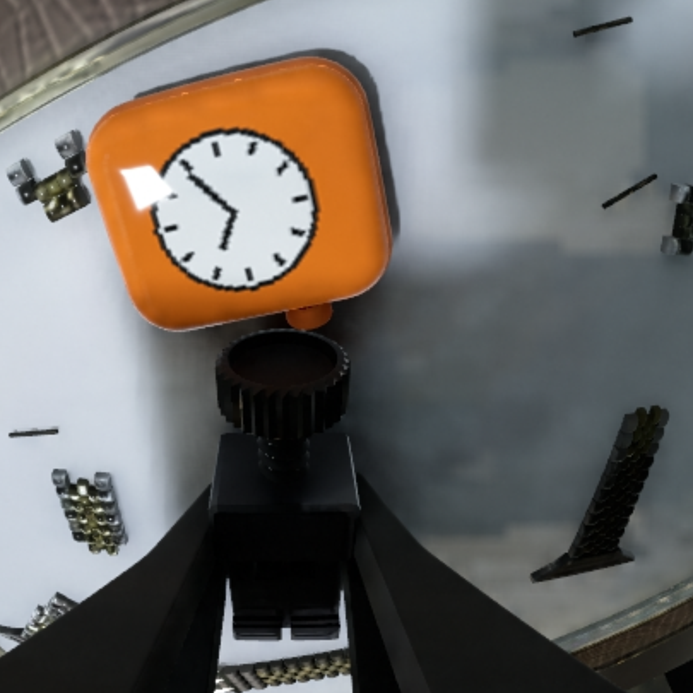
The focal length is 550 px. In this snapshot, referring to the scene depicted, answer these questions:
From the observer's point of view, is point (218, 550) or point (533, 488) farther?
point (533, 488)

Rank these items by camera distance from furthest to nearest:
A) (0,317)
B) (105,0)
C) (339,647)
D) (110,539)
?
1. (339,647)
2. (110,539)
3. (0,317)
4. (105,0)

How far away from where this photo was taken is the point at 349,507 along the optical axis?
0.280 ft

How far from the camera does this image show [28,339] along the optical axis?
8.9 centimetres

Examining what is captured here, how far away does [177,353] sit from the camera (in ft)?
0.30

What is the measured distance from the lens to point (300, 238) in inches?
2.86

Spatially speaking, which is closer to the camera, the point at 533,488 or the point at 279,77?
the point at 279,77

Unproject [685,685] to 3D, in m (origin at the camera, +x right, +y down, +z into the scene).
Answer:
(0.339, 0.336, 0.403)

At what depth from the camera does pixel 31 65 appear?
2.45 inches

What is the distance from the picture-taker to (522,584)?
0.14 meters

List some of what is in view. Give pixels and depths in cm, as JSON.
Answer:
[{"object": "orange watch", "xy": [195, 192], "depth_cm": 6.8}, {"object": "watch band", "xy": [645, 437], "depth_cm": 11.3}]

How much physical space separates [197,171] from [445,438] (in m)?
0.07

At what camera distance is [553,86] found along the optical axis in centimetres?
7.7

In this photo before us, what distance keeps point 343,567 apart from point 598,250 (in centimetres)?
7.8

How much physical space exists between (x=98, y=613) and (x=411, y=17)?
0.299 feet

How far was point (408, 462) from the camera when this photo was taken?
0.362ft

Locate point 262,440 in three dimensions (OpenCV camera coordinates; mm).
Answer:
(-13, 15, 88)
